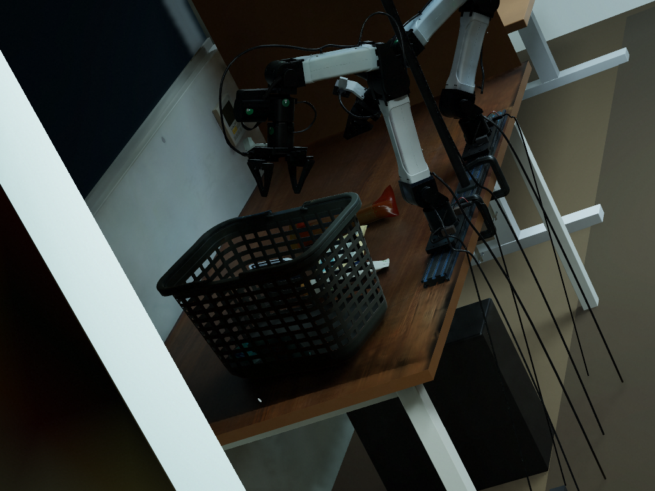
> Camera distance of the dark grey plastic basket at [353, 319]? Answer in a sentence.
Seen from the camera, the dark grey plastic basket at [353, 319] lies at a depth of 13 ft.
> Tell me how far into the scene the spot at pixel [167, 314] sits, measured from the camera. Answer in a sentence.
From where the picture was taken, the spot at pixel [167, 314] is about 15 ft away.
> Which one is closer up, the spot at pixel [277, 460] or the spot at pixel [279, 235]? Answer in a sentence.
Measured from the camera, the closer of the spot at pixel [277, 460] and the spot at pixel [279, 235] is the spot at pixel [279, 235].
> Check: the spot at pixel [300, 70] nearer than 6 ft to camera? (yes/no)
No
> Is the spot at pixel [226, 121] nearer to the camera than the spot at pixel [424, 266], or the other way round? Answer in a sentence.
Between the spot at pixel [226, 121] and the spot at pixel [424, 266], the nearer to the camera turns out to be the spot at pixel [424, 266].
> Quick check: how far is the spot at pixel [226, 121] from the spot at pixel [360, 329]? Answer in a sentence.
The straight-line distance between the spot at pixel [226, 121] and the spot at pixel [360, 329] is 4 ft.
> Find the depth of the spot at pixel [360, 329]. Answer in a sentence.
Relative to the camera, the spot at pixel [360, 329] sits at a depth of 13 ft.
